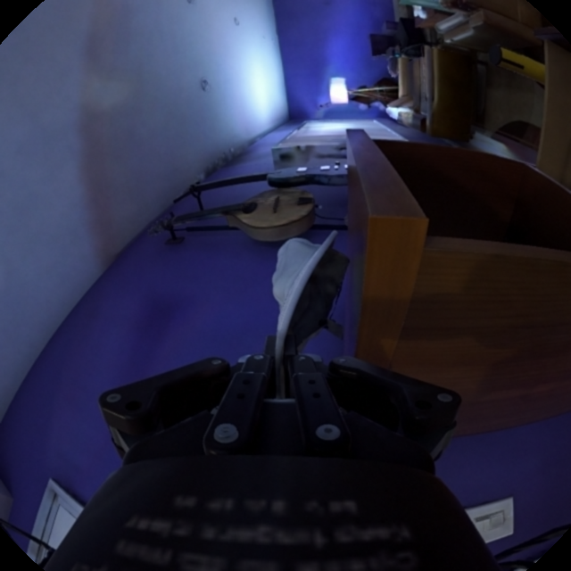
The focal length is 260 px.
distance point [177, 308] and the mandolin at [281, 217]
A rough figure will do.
About 0.44 m
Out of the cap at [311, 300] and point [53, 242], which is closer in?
The cap at [311, 300]
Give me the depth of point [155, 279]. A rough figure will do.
About 0.86 m
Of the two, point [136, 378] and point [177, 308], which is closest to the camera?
Point [136, 378]
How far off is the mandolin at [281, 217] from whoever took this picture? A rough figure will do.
About 0.82 m
